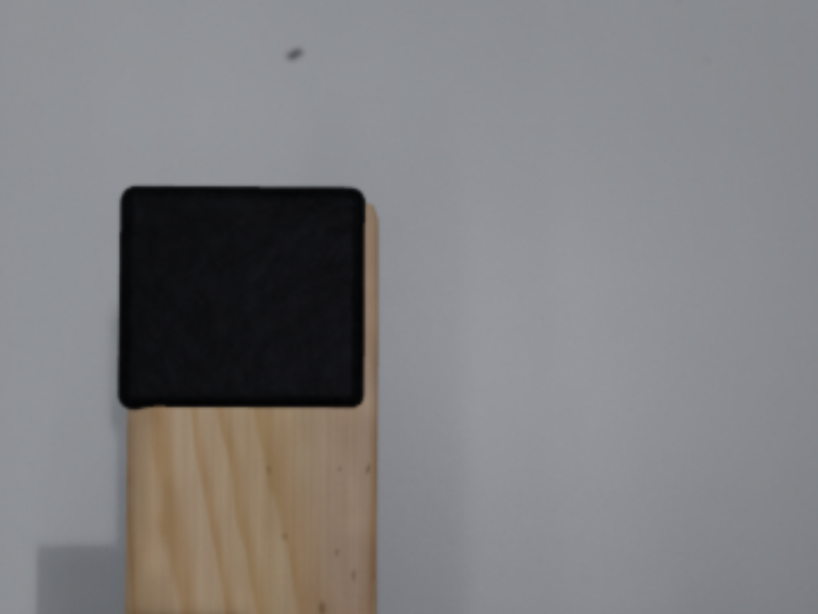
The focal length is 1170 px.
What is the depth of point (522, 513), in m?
0.24
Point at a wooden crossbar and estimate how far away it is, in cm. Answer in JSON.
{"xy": [249, 421], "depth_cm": 13.0}
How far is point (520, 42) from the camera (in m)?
0.24
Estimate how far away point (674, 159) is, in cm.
24.0
